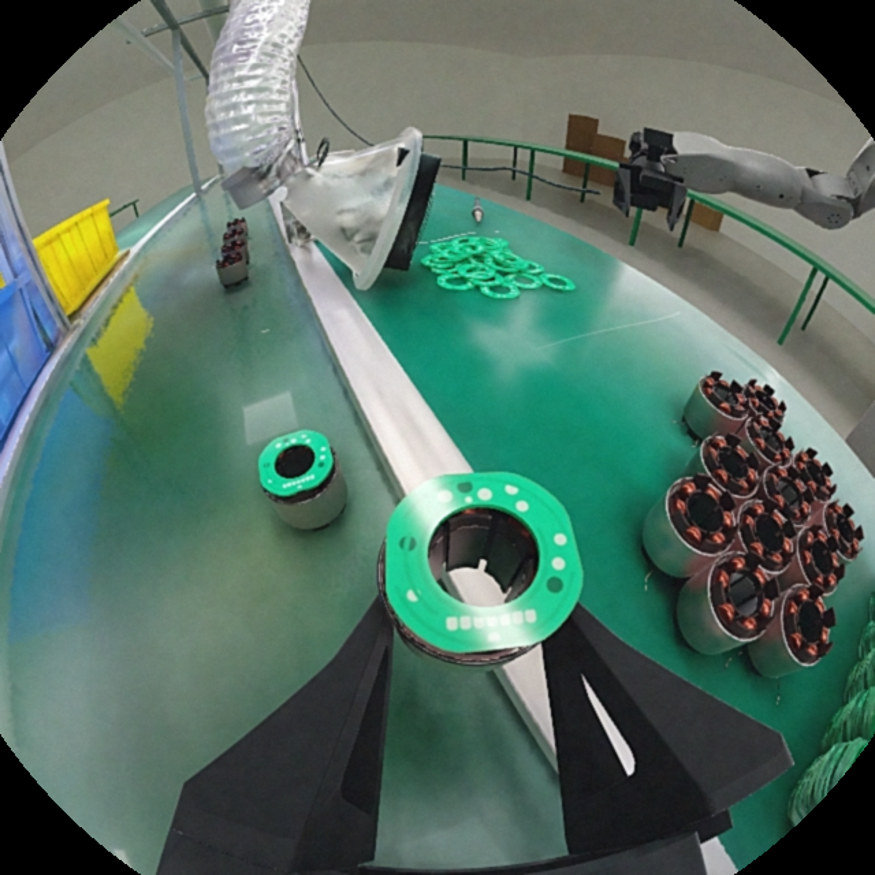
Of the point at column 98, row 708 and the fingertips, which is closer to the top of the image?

The fingertips.

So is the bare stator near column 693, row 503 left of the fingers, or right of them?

Right.

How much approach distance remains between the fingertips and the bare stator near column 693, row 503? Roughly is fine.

About 2 in.

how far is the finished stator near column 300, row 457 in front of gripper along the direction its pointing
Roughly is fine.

About 4 in.

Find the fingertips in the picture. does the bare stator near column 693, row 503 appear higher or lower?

Higher.

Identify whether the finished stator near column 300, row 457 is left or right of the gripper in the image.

Left.

